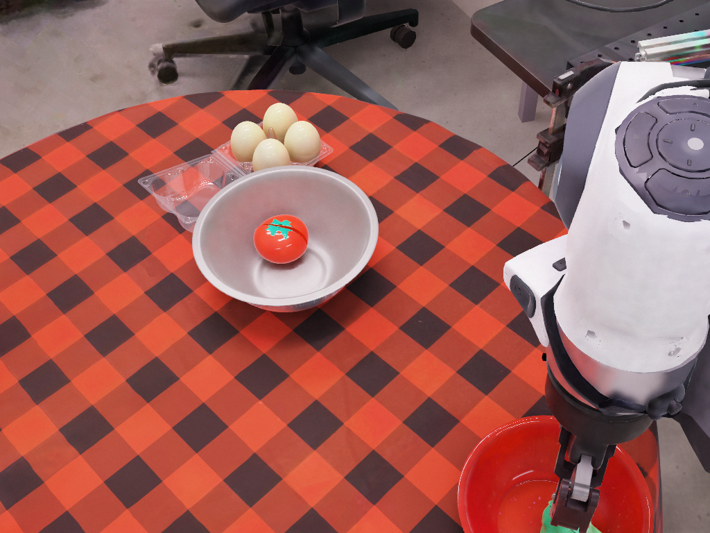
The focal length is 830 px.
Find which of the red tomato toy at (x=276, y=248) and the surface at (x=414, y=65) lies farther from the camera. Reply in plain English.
I'd go with the surface at (x=414, y=65).
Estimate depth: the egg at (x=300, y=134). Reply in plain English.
I'd say 38.9 inches.
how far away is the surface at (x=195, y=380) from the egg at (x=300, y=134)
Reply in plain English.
Roughly 12.7 inches.
